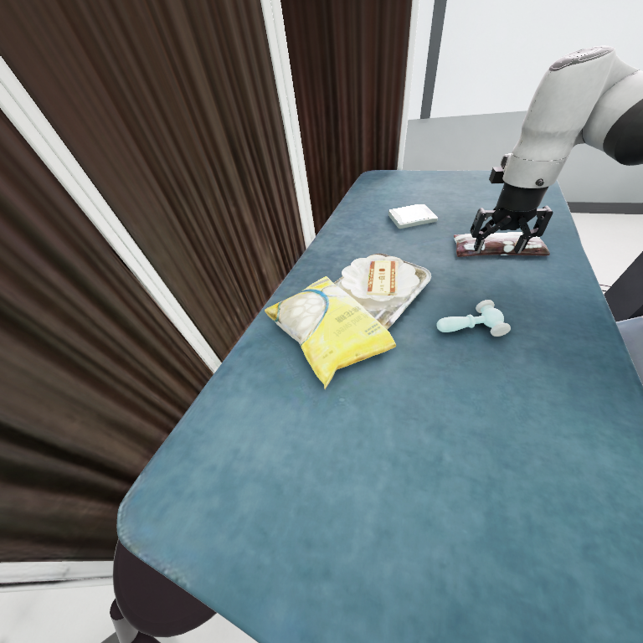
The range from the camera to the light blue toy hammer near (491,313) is 19.9 inches.
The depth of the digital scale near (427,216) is 32.0 inches.
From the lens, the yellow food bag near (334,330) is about 19.6 inches away.
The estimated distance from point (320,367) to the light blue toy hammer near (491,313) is 13.7 inches.
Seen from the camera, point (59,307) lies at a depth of 19.1 inches.
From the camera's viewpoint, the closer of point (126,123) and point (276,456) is point (276,456).
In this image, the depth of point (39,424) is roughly 19.3 inches.
